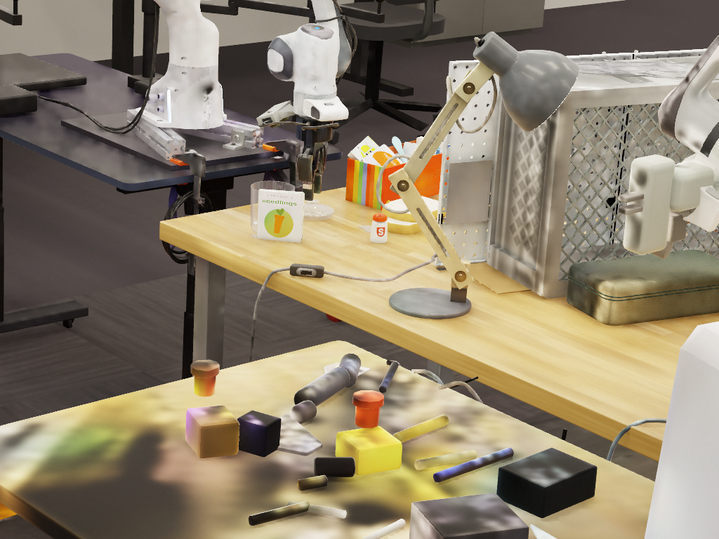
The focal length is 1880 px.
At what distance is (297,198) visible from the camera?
371.9 centimetres

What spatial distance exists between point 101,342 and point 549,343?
221.4 centimetres

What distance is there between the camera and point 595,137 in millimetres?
3727

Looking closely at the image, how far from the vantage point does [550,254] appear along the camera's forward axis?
11.393 feet

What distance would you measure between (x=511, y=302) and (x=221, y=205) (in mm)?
1002

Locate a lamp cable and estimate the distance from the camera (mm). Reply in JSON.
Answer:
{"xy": [434, 255], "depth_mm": 3385}

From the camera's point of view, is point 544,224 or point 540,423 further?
point 540,423

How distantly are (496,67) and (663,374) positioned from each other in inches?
23.63

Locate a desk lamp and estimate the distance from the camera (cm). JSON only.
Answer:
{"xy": [526, 97], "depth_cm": 322.5}

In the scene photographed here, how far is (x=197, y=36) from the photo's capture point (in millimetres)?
4138

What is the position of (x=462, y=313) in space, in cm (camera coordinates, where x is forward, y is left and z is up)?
(338.2, -18.5, -7.9)

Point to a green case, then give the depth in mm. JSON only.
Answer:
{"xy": [698, 288], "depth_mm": 3435}

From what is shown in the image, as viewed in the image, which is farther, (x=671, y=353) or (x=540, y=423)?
(x=540, y=423)

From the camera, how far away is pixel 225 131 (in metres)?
4.278

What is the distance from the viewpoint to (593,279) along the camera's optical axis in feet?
11.152

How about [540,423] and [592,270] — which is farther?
[540,423]

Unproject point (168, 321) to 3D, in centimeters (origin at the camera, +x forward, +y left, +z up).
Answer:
(541.5, 55.0, -14.9)

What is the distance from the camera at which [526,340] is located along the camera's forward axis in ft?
10.783

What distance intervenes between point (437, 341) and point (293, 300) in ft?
7.909

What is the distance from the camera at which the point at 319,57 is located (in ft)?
12.426
